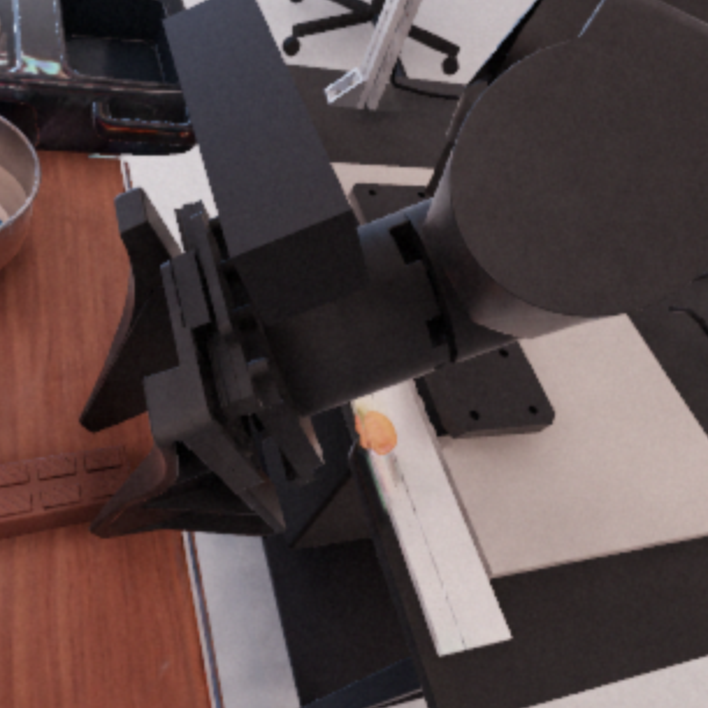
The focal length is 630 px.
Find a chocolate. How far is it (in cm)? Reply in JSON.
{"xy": [17, 490], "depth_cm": 27.6}
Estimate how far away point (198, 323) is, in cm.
17.9
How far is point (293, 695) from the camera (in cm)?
94.2
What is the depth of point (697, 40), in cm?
12.4
